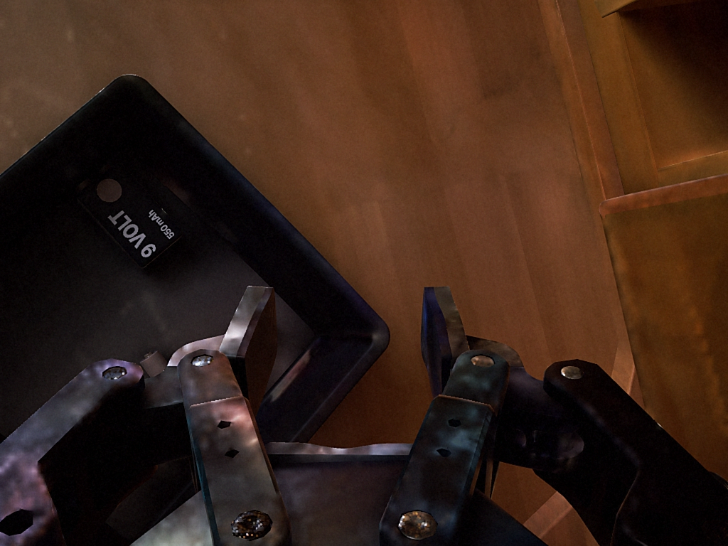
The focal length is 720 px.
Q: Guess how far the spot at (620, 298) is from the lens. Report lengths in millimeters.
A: 269 mm
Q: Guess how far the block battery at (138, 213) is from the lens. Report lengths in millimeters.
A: 336 mm
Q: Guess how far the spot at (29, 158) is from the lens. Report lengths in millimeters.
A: 293 mm
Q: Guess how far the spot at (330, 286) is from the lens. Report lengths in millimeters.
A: 337 mm
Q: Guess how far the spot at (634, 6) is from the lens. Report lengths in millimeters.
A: 261 mm
